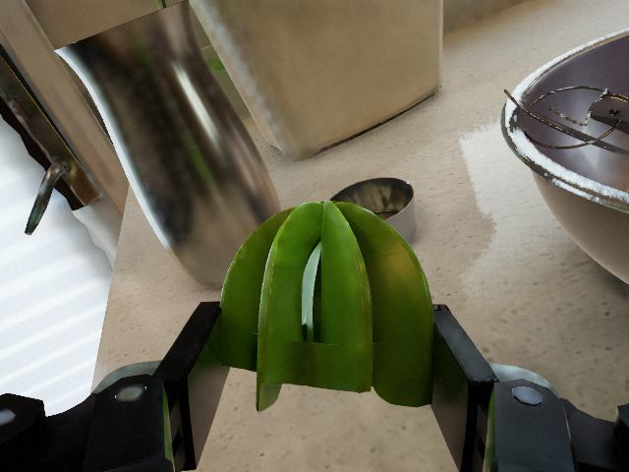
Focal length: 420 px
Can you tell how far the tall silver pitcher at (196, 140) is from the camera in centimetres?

23.0

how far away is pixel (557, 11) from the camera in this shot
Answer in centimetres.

56.7

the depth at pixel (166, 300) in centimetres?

29.0

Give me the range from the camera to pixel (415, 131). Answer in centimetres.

39.2

